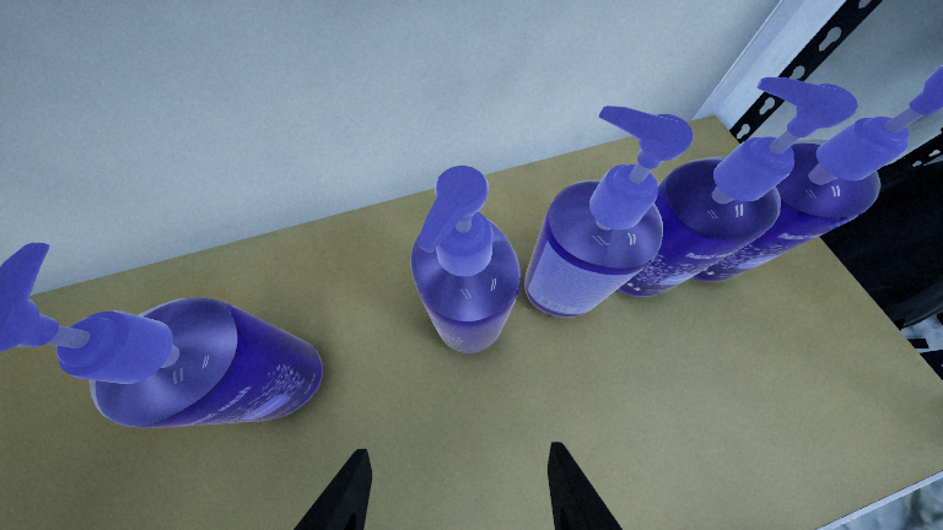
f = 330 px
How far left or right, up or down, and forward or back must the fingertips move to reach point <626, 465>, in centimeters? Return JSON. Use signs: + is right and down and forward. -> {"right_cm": 12.9, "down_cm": 16.7, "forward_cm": 10.2}
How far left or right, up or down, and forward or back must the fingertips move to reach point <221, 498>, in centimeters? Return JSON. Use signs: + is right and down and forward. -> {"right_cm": -19.1, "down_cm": 18.2, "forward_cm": 8.4}
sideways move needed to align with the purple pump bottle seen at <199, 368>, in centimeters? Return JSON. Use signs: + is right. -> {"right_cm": -13.4}
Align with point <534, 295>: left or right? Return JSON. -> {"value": "right"}
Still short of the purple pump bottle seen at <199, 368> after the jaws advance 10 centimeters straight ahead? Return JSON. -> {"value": false}
